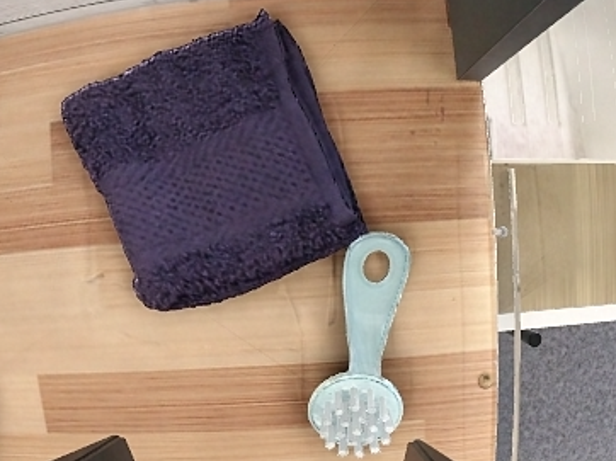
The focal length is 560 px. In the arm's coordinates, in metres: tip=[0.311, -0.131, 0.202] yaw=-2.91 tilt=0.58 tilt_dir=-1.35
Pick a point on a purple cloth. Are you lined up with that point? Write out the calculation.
Purple cloth: pixel (218, 152)
Where the gripper would land: (286, 333)
Offset right in the picture ≈ -0.028 m
Offset up in the picture ≈ 0.080 m
Picture right, in the arm's axes = (cos(yaw), sin(yaw)) = (cos(-2.91), sin(-2.91)) = (-0.973, -0.230)
Picture up, in the arm's axes = (-sin(yaw), cos(yaw)) = (0.230, -0.973)
Move = offset right · picture right + offset up · picture up = -0.028 · (-0.973, -0.230) + 0.080 · (0.230, -0.973) = (0.046, -0.071) m
New position = tip + move = (0.311, -0.131) + (0.046, -0.071) = (0.357, -0.202) m
Length of the move = √(0.046² + (-0.071)²) = 0.085 m
Lined up (within 0.02 m)? 0.085 ≥ 0.02, so no
